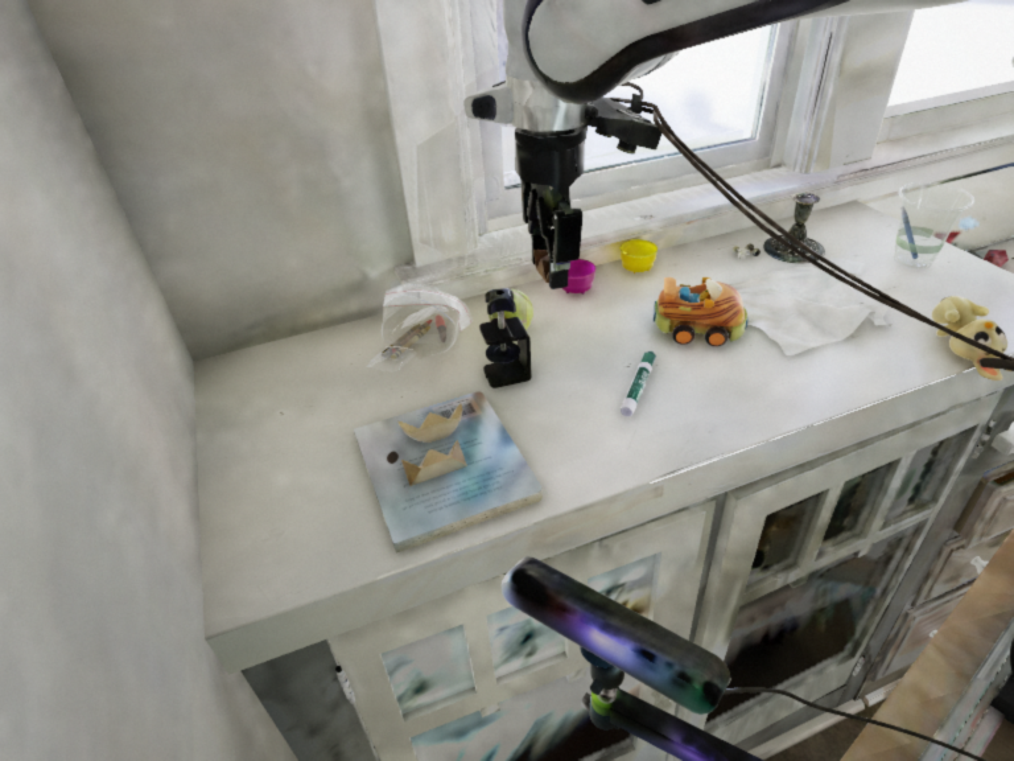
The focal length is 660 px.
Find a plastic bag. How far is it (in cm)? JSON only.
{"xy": [412, 326], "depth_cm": 85.0}
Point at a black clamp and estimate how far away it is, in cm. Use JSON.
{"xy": [512, 357], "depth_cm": 82.0}
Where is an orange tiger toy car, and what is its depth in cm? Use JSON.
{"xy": [707, 311], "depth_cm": 86.0}
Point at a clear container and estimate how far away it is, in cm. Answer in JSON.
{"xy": [927, 213], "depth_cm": 93.4}
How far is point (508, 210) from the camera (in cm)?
101.6
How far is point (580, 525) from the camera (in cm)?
69.1
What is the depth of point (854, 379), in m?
0.806
